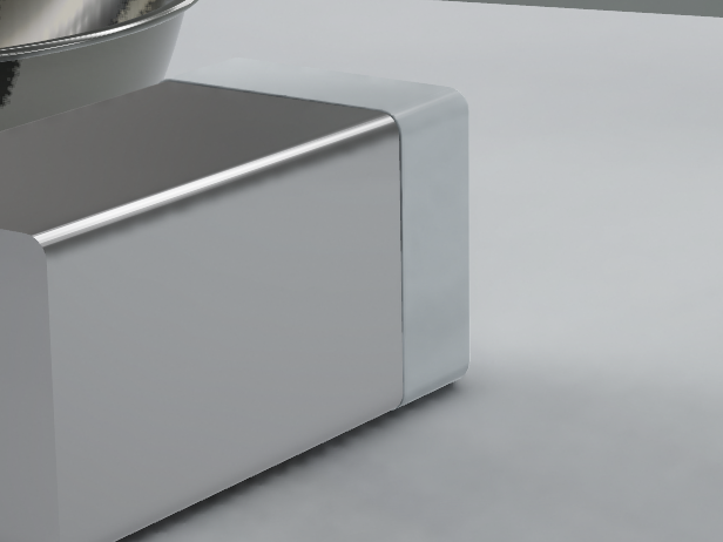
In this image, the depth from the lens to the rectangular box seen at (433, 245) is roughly 60.2cm.
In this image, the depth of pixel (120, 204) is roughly 52.7cm.
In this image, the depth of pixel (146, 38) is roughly 67.9cm.
